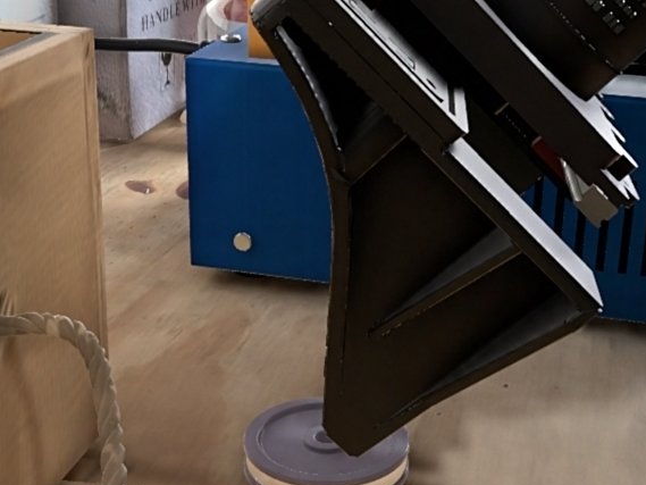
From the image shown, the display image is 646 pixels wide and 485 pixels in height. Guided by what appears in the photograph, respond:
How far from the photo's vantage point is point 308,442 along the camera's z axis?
0.347 m

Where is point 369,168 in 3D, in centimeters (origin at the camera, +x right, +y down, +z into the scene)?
(1.0, -1.6, 26.6)

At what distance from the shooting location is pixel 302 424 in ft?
1.181

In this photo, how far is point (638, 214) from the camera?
1.375 ft

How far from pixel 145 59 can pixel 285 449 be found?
1.184 feet

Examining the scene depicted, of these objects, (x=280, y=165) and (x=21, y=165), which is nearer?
(x=21, y=165)

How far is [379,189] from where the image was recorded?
27.7 cm

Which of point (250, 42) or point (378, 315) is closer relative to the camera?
point (378, 315)

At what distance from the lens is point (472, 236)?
0.916ft

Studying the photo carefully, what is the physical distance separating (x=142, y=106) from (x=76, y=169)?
35.3 cm

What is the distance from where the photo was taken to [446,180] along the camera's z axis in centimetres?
27.4

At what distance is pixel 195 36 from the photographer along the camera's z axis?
725mm

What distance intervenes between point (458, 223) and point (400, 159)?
2.0cm

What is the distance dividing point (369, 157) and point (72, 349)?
110 millimetres

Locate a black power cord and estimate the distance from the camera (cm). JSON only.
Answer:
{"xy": [116, 47], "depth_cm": 61.6}

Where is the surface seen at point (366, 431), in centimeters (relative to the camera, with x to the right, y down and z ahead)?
(1.1, 4.7, 30.4)

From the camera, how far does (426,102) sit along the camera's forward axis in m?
0.249
